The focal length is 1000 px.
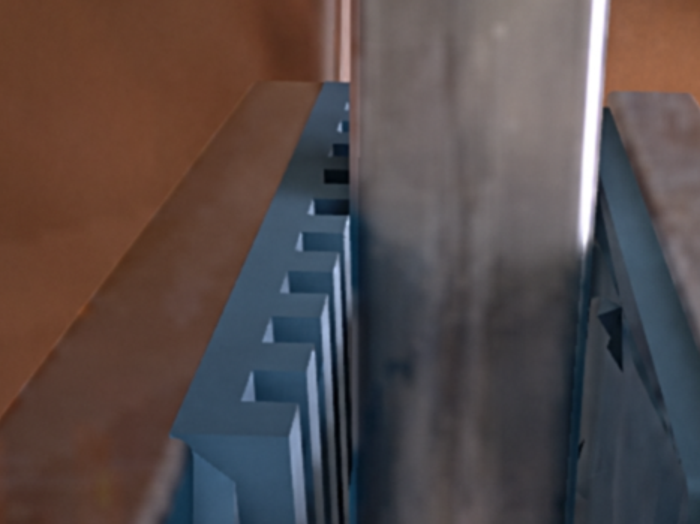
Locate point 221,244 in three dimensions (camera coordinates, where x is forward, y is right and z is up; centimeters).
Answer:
(4.7, -0.6, 0.1)

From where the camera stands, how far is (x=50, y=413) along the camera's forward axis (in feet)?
0.115

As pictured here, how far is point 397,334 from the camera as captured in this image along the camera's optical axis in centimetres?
5.1

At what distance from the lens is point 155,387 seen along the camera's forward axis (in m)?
0.036

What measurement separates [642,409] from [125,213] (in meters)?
0.089

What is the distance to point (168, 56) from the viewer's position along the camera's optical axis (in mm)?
117

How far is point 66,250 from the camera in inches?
4.69

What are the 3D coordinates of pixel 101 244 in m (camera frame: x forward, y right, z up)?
(0.119, -0.028, 0.002)

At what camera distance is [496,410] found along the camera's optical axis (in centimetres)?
5.1

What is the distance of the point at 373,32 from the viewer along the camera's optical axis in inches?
1.87

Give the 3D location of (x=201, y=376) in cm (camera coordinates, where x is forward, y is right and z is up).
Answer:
(3.7, -0.5, -0.4)

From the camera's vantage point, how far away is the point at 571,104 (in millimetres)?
47

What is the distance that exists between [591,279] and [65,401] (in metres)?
0.028

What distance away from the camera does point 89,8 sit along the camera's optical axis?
118 mm
